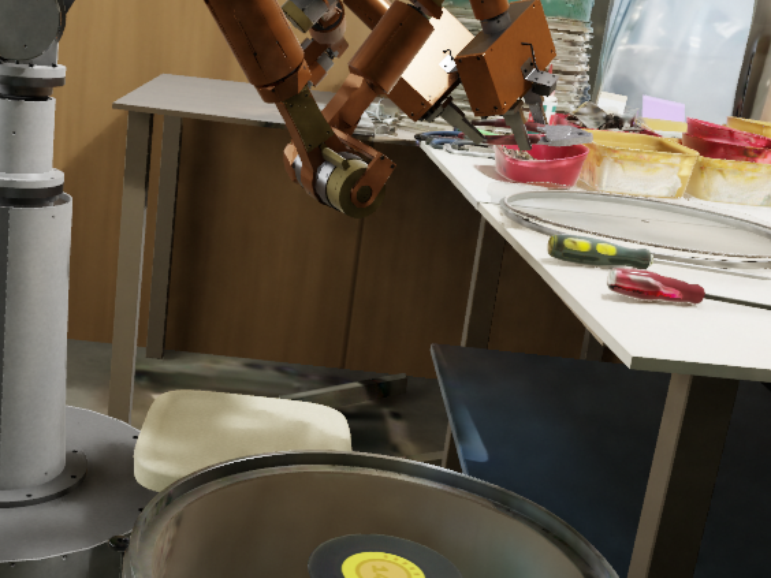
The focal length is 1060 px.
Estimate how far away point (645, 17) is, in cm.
227.6
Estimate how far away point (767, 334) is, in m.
1.016
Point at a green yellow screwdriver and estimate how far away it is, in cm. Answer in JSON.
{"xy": [609, 257], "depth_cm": 120.3}
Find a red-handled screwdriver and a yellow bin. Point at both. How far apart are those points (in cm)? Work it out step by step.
Red-handled screwdriver: pixel (647, 283), depth ≈ 107.3 cm
Yellow bin: pixel (744, 189), depth ≈ 176.2 cm
Gap in the image plane ≈ 42.7 cm
Depth gap = 176.2 - 107.3 = 68.9 cm
Distance = √(gap in the image plane² + depth gap²) = √(42.7² + 68.9²) = 81.1 cm
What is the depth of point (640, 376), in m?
2.021
